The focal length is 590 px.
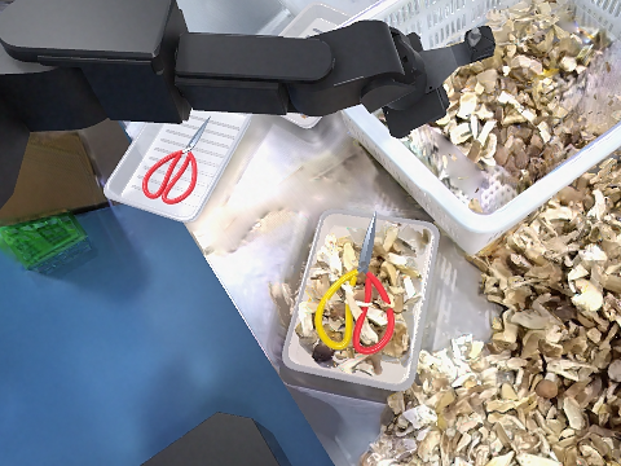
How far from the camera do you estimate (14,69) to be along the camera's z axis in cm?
56.0

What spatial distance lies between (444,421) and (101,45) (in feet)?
1.966

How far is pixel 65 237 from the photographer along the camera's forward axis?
200.1cm

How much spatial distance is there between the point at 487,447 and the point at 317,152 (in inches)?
21.23

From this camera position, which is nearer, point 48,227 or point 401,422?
point 401,422

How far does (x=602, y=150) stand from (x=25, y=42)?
2.131 feet

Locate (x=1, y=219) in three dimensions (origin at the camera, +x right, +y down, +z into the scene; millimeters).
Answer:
(-1052, -46, 2047)

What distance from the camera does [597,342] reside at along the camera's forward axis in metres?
0.730

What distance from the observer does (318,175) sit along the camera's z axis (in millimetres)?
1001

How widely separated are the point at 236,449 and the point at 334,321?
655 millimetres

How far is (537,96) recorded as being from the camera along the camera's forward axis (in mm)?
918

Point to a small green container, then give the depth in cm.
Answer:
[48,249], 199.0 cm

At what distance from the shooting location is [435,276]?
88.2 centimetres

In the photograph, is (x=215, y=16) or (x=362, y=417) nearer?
(x=362, y=417)

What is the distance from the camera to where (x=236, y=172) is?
1.032 m

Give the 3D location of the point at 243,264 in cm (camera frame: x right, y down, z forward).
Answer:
(-10.6, 5.0, 94.5)

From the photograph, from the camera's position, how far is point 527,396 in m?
0.767

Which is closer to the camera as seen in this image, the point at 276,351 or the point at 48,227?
the point at 276,351
